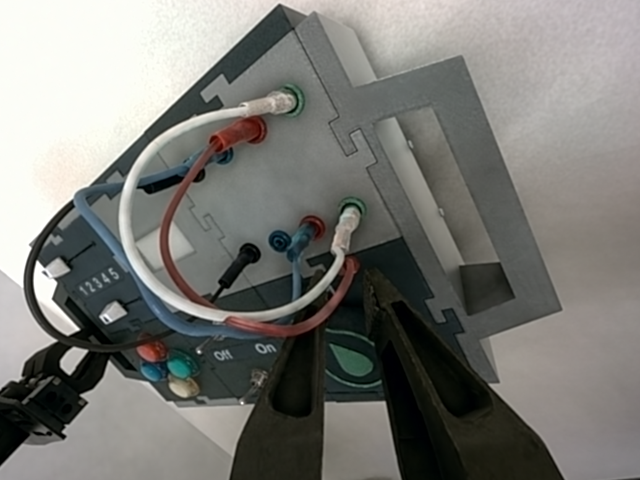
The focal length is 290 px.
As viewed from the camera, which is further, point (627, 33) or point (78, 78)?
point (78, 78)

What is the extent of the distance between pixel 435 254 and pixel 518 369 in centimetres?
20.3

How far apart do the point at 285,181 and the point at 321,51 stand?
58 mm

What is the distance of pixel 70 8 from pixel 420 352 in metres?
0.346

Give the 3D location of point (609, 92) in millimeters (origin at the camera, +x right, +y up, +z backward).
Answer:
(153, 79, -161)

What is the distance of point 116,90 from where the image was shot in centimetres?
24.3

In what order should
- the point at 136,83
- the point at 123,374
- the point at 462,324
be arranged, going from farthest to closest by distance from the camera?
the point at 123,374 → the point at 136,83 → the point at 462,324

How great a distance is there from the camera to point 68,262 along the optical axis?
24.2 cm

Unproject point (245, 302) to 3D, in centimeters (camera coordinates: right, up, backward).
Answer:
(-5.0, -4.1, -19.7)

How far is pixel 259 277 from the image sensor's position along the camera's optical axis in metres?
0.182

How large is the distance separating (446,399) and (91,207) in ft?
0.769

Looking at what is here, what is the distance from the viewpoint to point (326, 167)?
0.437ft

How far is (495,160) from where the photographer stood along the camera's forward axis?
0.371ft

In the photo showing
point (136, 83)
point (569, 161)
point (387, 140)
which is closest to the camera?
point (387, 140)

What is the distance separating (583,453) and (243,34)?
0.460 meters

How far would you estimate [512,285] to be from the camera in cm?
13.7

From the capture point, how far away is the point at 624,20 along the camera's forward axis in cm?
14.6

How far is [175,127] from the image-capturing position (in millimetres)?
79

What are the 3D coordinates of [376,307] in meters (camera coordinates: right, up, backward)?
(0.019, -0.022, -0.101)

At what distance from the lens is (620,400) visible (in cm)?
25.6

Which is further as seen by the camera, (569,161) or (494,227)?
(569,161)

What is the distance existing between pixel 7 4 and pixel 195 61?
192 millimetres

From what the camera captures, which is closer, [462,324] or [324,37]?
[324,37]
